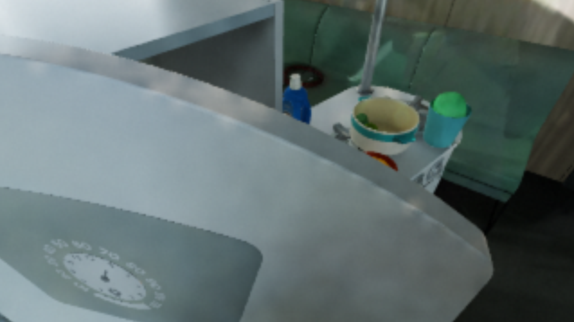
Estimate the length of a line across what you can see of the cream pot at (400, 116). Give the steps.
True size ≈ 11.7 cm
Edges: (351, 118), (415, 131)
Apparent size = √((415 - 351)² + (131 - 118)²) = 65 px
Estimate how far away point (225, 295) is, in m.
0.12
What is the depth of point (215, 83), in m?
0.38
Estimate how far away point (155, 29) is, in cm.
21.8
